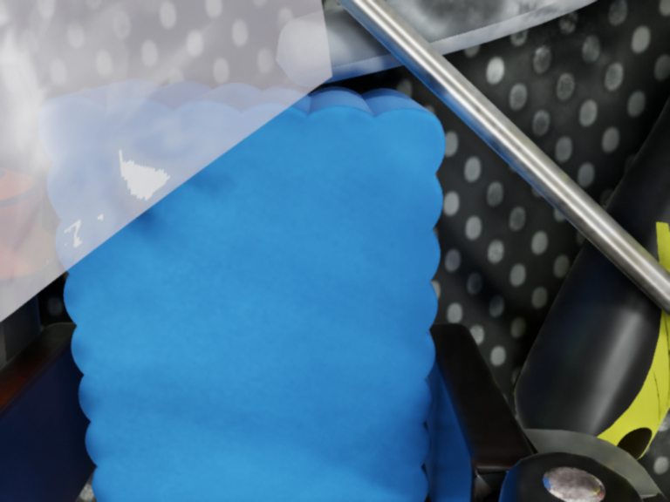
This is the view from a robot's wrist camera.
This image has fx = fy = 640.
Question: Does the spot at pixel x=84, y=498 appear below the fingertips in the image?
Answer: Yes.

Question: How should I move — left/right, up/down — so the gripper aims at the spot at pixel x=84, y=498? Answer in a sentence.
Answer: For the TCP to aim directly at the spot at pixel x=84, y=498, the required in-plane correction is 3.6 cm left and 3.1 cm down.

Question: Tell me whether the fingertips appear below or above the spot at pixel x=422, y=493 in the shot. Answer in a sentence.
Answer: In the shot, the fingertips are above the spot at pixel x=422, y=493.

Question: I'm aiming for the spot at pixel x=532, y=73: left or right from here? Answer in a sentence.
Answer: To reach the spot at pixel x=532, y=73, the hand has to go right.

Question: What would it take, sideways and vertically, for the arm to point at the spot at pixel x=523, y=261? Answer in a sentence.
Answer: Depth aside, aligning with the spot at pixel x=523, y=261 needs a move of 4.3 cm right and 1.6 cm up.

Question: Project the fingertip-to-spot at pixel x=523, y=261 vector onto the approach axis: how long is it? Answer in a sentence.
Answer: Projected onto the approach axis, the distance from the fingertips to the spot at pixel x=523, y=261 comes to 0.8 cm.

